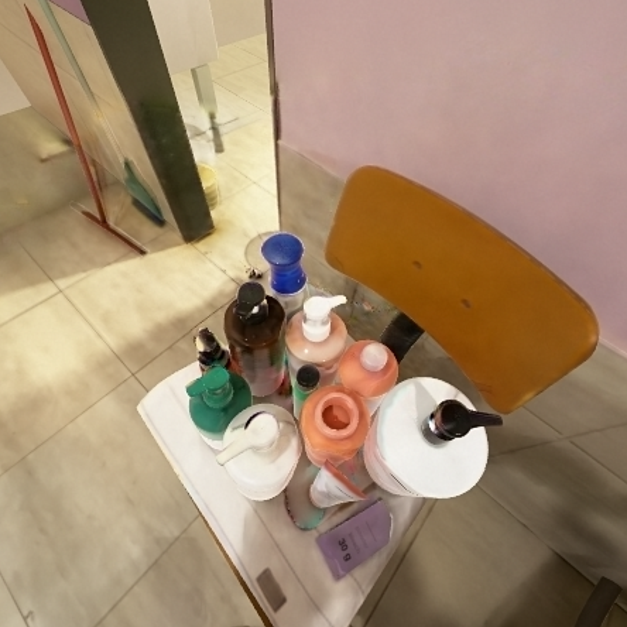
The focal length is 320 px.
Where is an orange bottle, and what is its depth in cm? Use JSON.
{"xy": [335, 411], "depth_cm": 37.0}
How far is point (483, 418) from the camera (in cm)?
26.5
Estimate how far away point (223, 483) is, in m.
0.48
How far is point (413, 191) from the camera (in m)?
0.40
